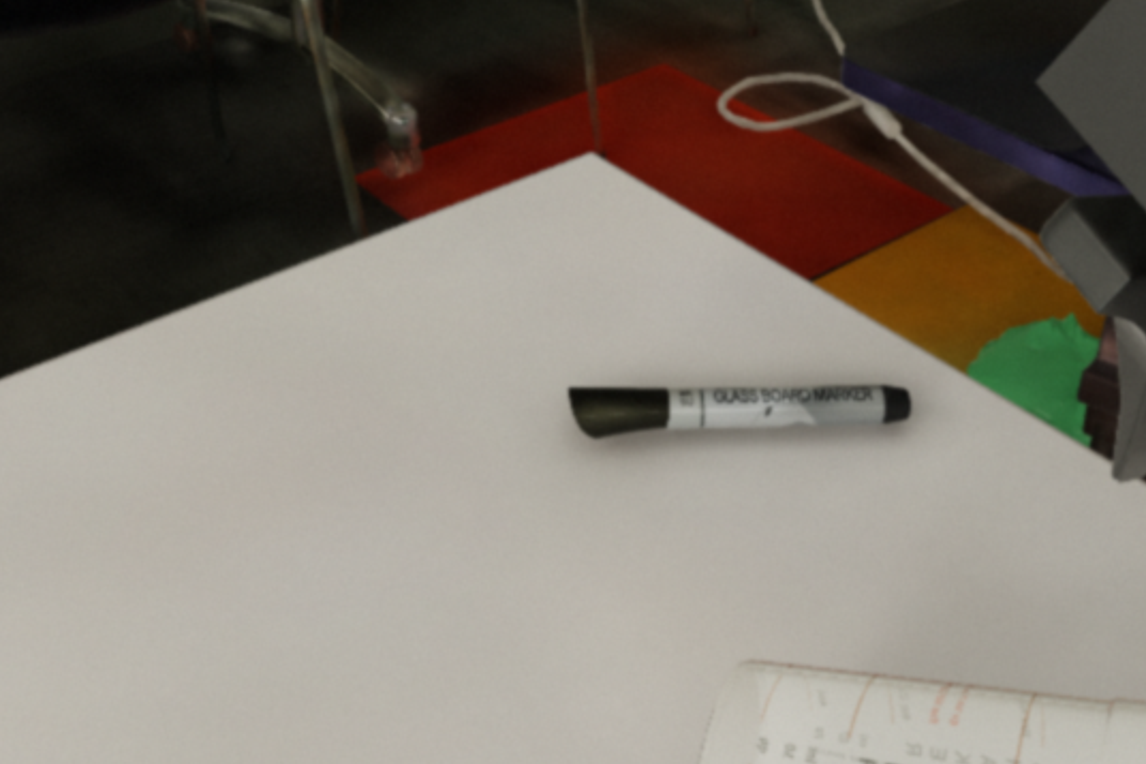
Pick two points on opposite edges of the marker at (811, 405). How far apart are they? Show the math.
Real span ≈ 9.6 cm
Edges: (669, 408), (910, 404)
Span in the image = √((910 − 669)² + (408 − 404)²) = 241 px
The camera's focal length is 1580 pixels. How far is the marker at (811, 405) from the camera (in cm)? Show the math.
Distance from the camera = focal length × real span ÷ span in the image = 1580 × 9.6 ÷ 241 = 62.9 cm
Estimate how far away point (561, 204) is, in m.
0.79
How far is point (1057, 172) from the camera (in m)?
0.72
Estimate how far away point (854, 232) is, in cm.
214.0
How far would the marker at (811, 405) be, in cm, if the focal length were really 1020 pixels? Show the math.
Distance from the camera = focal length × real span ÷ span in the image = 1020 × 9.6 ÷ 241 = 40.6 cm
